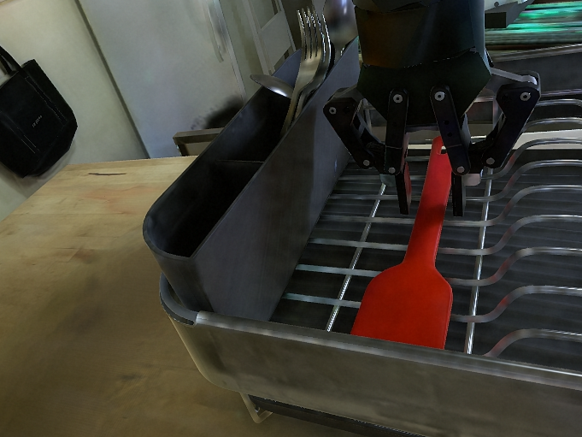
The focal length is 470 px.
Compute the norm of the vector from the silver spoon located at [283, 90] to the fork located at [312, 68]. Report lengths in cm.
2.9 cm

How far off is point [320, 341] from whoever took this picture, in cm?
21.5 cm

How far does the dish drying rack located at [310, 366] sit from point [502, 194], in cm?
22.3 cm

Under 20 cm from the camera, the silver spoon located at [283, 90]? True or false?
false

